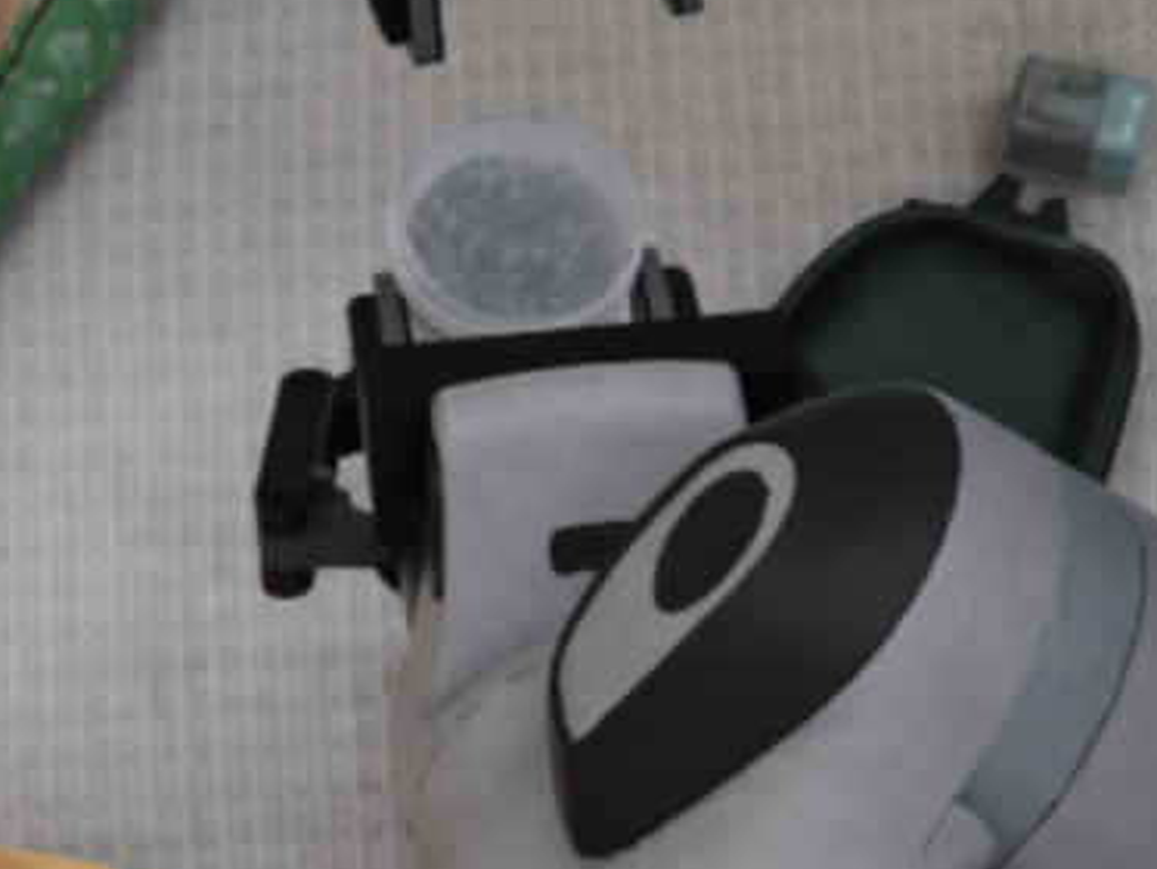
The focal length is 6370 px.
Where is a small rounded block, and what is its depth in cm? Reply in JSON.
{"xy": [1133, 113], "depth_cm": 161.8}
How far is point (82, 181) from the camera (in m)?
1.646
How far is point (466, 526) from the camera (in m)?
1.302
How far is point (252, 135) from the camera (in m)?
1.650
